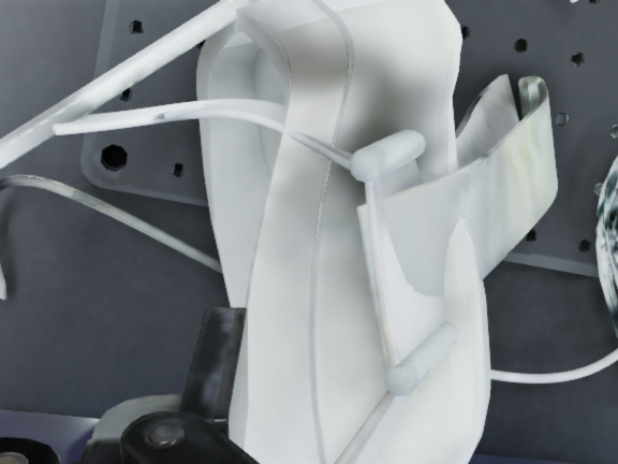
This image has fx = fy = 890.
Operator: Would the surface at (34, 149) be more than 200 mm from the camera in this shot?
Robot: yes
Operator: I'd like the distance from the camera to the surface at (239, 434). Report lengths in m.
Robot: It's 0.140 m away.
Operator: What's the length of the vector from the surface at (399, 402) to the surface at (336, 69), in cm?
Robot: I get 10.2 cm.
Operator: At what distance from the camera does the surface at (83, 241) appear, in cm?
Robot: Somewhere near 36.9 cm.
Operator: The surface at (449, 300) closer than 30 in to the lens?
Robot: yes
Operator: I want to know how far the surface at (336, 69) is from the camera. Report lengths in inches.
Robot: That's 10.3 in.
